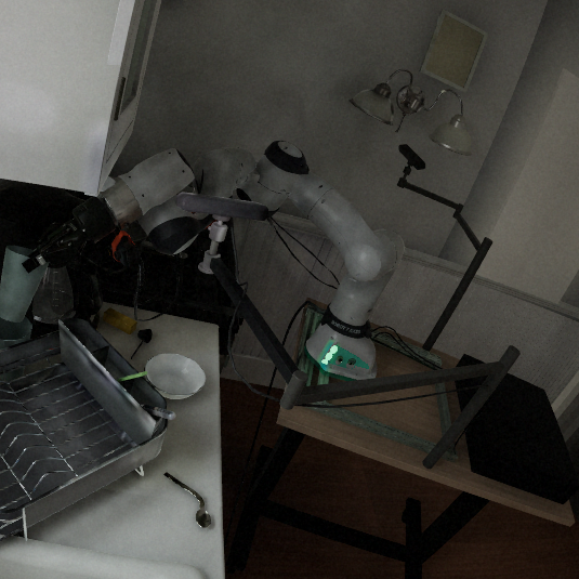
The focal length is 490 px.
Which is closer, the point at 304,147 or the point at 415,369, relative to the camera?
the point at 415,369

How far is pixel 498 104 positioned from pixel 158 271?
1612mm

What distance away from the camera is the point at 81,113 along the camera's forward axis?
572mm

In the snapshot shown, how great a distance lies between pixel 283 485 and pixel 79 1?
1977 mm

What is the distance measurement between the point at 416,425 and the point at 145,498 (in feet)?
2.71

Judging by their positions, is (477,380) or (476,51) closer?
(477,380)

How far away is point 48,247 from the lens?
768 mm

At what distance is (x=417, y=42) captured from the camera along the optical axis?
176.8cm

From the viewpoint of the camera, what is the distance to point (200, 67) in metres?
1.72

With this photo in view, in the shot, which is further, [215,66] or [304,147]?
[304,147]

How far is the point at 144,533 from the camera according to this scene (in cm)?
71.1

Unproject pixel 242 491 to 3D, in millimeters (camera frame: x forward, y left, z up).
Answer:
(1921, 181, -850)

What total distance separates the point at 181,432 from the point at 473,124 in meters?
1.79

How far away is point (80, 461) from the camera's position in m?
0.77

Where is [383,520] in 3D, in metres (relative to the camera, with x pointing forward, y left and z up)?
(2.050, -0.466, -1.042)

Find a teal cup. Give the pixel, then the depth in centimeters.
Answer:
(12, 286), 76.9 centimeters

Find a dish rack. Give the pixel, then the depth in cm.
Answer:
(47, 468), 72.5 cm

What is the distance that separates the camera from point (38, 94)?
1.790 ft

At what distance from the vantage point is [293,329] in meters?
2.41
